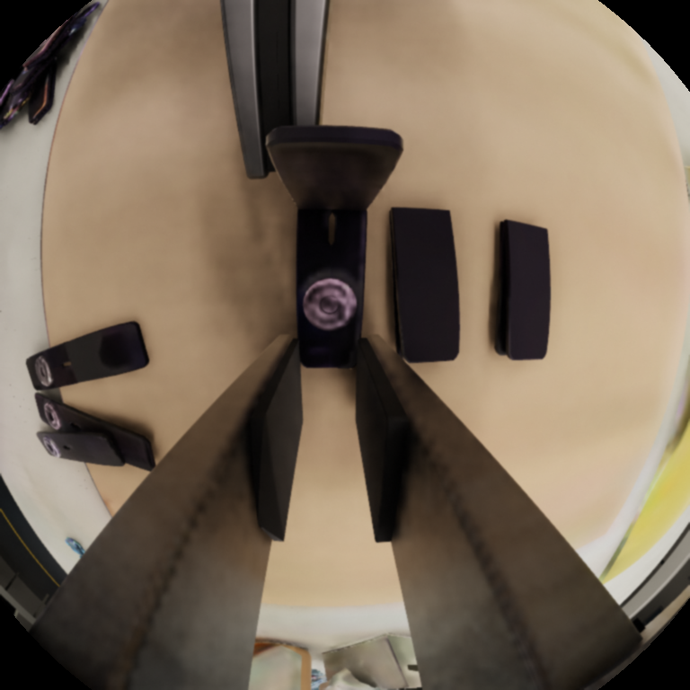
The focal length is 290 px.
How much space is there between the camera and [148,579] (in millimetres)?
12

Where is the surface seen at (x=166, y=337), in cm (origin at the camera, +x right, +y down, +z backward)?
(-6.4, -0.3, -9.2)

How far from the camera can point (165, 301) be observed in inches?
3.52

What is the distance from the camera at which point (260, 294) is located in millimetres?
91

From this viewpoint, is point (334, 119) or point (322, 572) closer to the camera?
point (334, 119)

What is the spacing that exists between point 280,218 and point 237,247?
1.7 cm

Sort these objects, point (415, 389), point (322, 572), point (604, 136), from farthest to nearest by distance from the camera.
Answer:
1. point (322, 572)
2. point (604, 136)
3. point (415, 389)

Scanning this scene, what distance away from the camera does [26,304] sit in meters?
0.090

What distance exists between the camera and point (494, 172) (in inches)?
3.27

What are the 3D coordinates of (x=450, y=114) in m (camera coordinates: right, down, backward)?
(0.037, -0.081, -0.077)

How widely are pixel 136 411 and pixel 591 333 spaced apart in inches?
7.90

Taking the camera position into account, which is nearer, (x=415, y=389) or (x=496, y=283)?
(x=415, y=389)

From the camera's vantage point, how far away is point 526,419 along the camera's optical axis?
0.108 meters

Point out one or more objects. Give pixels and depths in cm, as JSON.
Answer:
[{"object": "black strap clip", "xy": [126, 353], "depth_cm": 9.0}]

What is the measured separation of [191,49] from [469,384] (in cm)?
17.5

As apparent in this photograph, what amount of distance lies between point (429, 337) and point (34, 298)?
186mm

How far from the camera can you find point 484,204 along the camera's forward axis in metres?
0.086

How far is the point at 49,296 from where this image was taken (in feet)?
0.277
